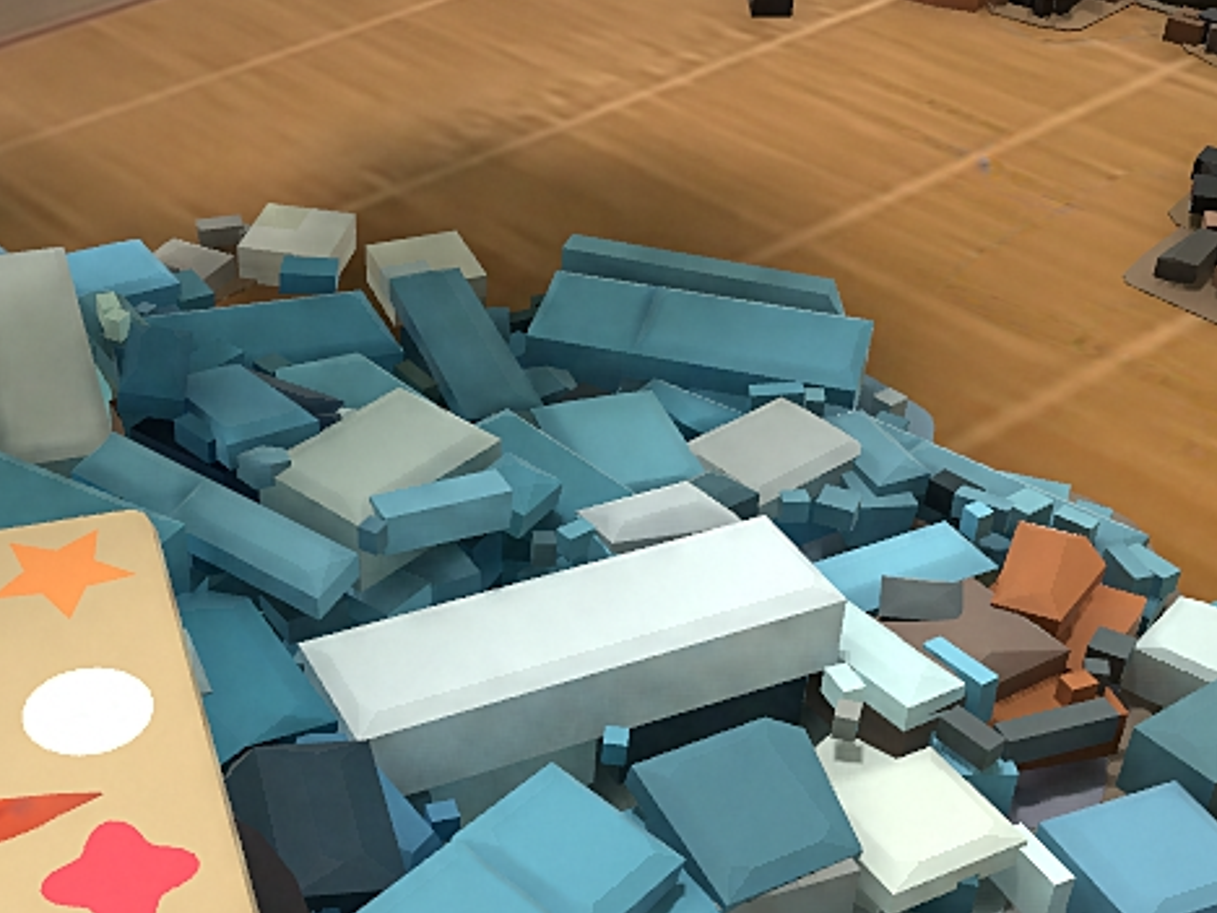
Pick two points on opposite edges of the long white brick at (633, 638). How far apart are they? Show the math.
Physical size ≈ 5.9 cm
Edges: (338, 723), (830, 582)
Size in the image = √((830 - 338)² + (723 - 582)²) = 512 px
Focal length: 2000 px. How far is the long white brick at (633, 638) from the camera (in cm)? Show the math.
Distance from the camera = focal length × physical size / size in the image = 2000 × 5.9 / 512 = 23.0 cm
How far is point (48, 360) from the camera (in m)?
0.259
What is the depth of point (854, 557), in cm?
24.6
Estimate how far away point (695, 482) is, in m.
0.251
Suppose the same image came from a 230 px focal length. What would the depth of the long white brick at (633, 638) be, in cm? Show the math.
Distance from the camera = focal length × physical size / size in the image = 230 × 5.9 / 512 = 2.7 cm
